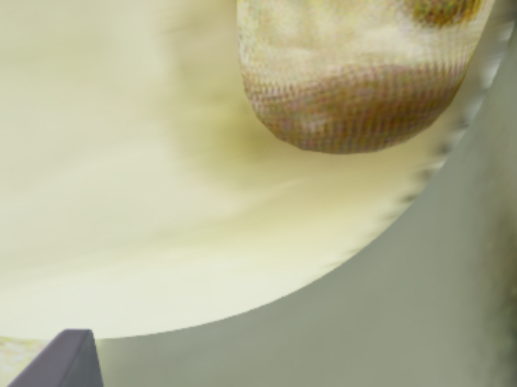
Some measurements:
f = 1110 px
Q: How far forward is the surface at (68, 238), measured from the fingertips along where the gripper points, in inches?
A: 4.4
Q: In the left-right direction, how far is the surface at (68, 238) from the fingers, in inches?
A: 2.5 left
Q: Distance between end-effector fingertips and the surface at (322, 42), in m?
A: 0.118
